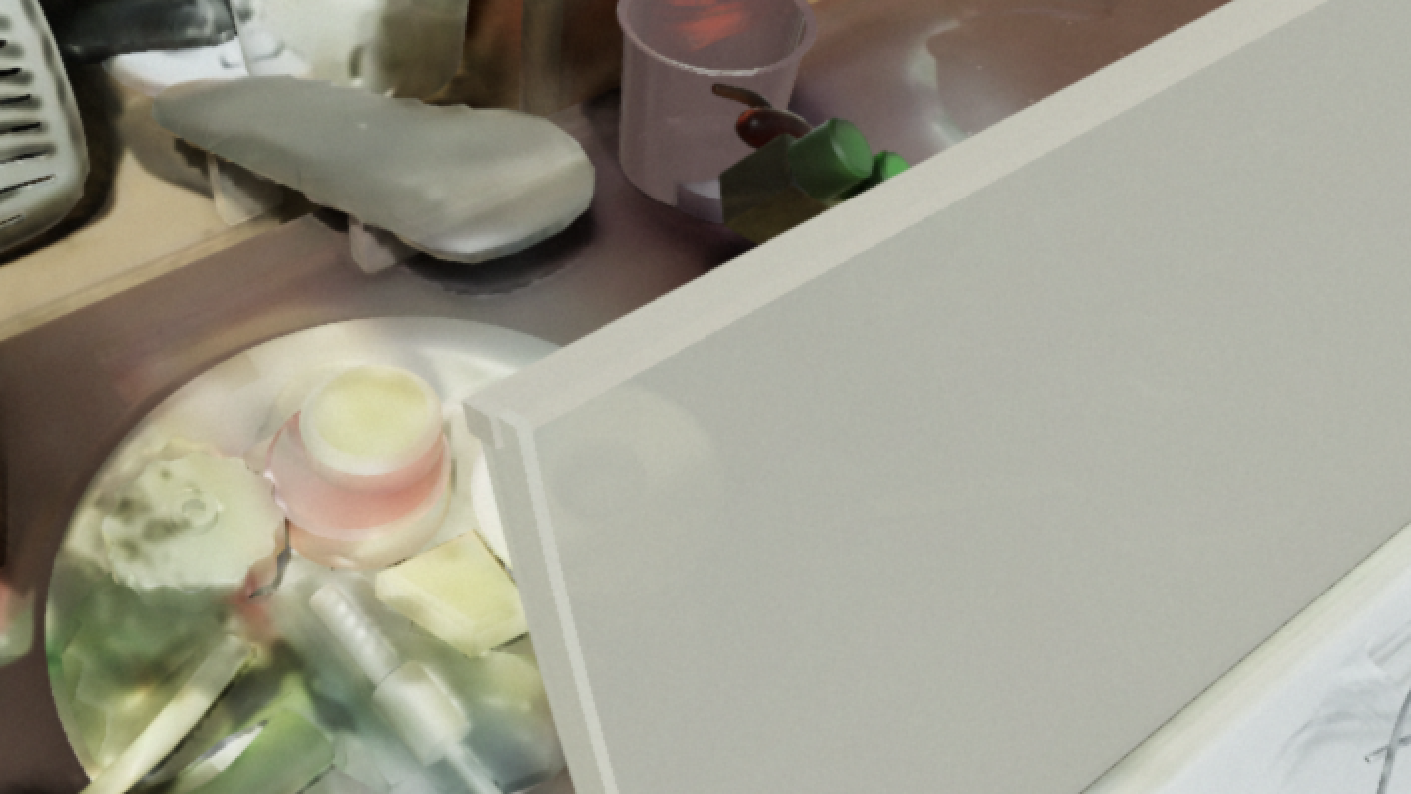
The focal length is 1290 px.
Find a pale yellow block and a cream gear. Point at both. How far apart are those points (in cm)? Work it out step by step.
Pale yellow block: at (477, 621), depth: about 31.1 cm
Cream gear: at (214, 553), depth: about 32.1 cm
Gap in the image plane: about 6.7 cm
Depth gap = 32.1 - 31.1 = 1.0 cm
Straight-line distance = sqrt(gap in the image plane^2 + depth gap^2) = sqrt(6.7^2 + 1.0^2) = 6.8 cm
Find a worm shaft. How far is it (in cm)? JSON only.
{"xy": [402, 707], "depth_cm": 29.4}
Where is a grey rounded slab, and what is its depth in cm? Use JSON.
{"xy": [370, 170], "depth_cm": 39.9}
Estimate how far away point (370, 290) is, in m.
0.419
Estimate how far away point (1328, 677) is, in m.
0.258
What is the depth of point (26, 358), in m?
0.395
